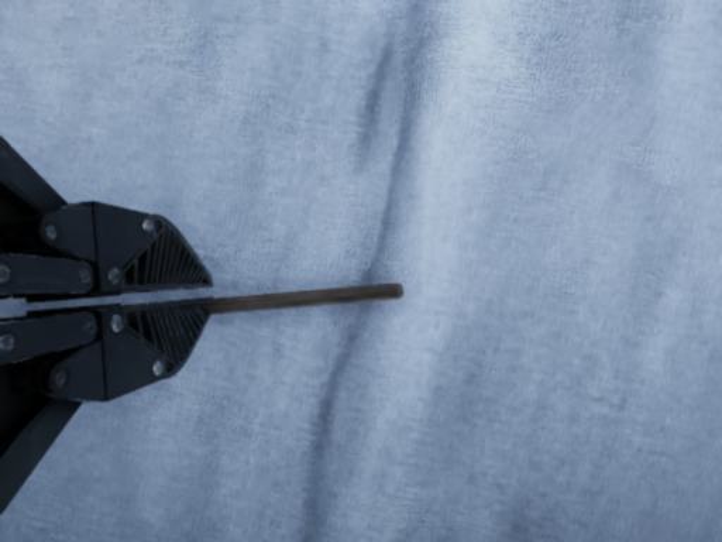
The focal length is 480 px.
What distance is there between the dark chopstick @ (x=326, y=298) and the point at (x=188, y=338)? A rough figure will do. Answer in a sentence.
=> They're about 5 cm apart.
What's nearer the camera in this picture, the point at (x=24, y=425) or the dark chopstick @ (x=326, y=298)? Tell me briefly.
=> Should be the point at (x=24, y=425).
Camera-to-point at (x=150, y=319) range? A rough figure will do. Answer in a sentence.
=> Its depth is about 15 cm.
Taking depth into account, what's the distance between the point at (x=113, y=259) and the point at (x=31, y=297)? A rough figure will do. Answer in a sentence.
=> That's roughly 2 cm.
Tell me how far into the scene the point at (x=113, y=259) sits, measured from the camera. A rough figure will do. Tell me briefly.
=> 13 cm.
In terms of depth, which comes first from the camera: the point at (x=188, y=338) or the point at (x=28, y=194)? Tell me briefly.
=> Going with the point at (x=28, y=194).
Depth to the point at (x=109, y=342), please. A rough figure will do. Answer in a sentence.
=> It's 13 cm away.
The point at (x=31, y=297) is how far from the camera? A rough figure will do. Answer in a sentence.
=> The depth is 13 cm.
